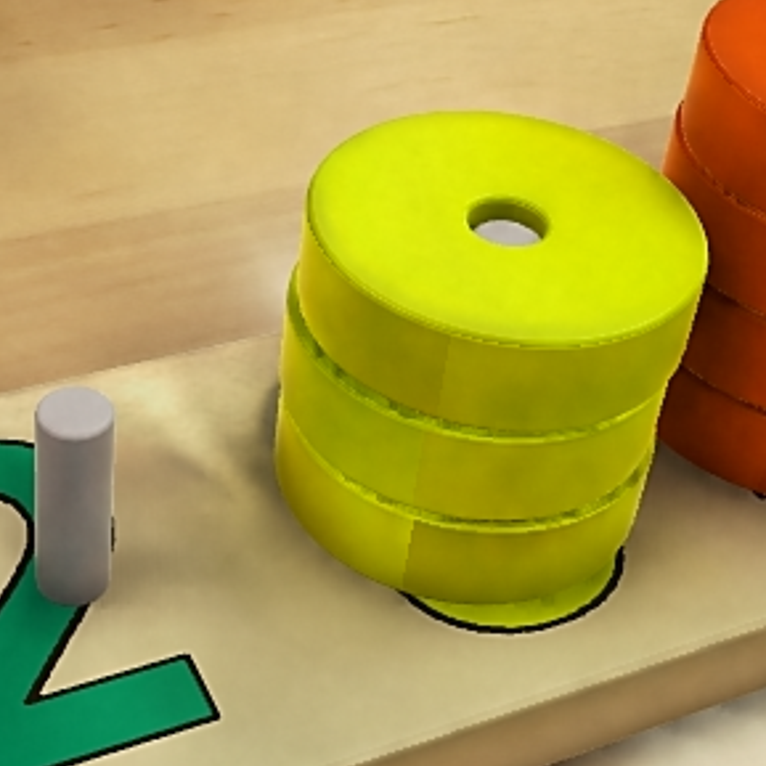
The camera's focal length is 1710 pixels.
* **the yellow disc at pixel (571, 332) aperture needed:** 35 mm
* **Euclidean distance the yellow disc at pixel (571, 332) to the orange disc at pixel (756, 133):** 29 mm
